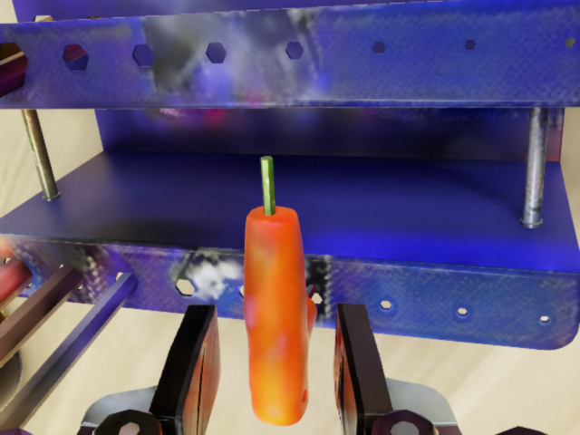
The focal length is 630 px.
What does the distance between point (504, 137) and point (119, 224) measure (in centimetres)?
14.1

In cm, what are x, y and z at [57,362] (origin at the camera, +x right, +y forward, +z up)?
(-6.2, 16.8, -3.8)

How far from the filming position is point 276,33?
0.518 feet

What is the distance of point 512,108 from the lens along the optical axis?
227 mm

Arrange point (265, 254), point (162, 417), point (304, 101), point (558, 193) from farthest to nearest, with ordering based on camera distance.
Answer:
point (558, 193) → point (304, 101) → point (265, 254) → point (162, 417)

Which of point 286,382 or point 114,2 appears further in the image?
point 114,2

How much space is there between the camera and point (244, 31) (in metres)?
0.16

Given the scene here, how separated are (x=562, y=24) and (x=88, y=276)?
0.520 feet

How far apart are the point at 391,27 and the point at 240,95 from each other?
0.04 meters

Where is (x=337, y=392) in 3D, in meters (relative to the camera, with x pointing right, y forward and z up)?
(0.010, 0.137, -0.038)

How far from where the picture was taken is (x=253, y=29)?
0.16m

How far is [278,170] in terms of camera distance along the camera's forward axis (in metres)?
0.24

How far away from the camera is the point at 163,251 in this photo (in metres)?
0.20

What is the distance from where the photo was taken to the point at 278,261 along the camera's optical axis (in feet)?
0.47

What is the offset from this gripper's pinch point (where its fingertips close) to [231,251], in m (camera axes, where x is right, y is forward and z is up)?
(-0.014, 0.036, 0.019)

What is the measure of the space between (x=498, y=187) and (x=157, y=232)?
0.12m

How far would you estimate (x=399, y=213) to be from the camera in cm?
20.2

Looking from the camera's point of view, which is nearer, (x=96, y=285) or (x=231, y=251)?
(x=231, y=251)

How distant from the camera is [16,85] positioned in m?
0.18

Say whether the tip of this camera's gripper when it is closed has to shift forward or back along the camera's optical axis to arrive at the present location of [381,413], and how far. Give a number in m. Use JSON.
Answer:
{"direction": "back", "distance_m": 0.038}

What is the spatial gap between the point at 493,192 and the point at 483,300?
0.05m

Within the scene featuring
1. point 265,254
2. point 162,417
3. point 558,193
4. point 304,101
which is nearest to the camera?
point 162,417

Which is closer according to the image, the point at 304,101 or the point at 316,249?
the point at 304,101

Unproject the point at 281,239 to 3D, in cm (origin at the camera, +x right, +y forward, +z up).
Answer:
(-0.2, 14.1, -0.5)

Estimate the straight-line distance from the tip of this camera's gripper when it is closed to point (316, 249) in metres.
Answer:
0.04

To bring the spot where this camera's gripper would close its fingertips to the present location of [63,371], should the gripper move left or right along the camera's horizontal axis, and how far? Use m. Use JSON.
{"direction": "left", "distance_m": 0.056}
